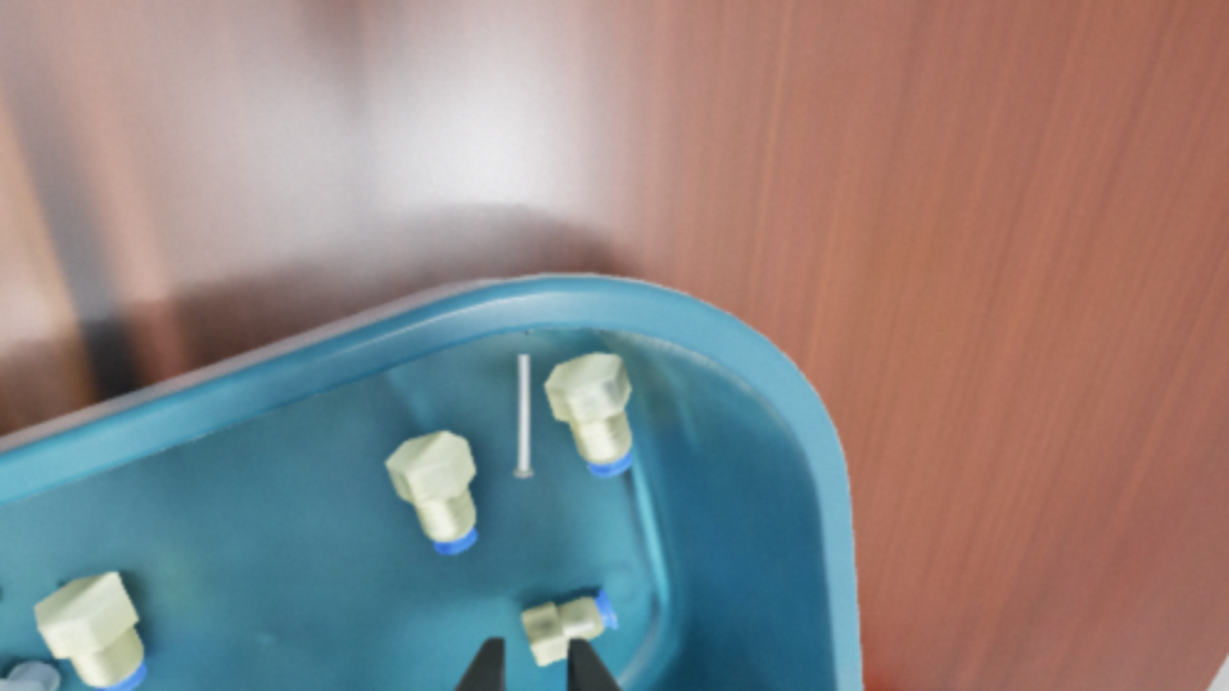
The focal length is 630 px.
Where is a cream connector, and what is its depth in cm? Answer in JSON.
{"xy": [422, 479], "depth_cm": 13.6}
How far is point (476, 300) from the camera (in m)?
0.074
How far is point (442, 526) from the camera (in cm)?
14.3
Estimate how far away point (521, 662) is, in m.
0.184
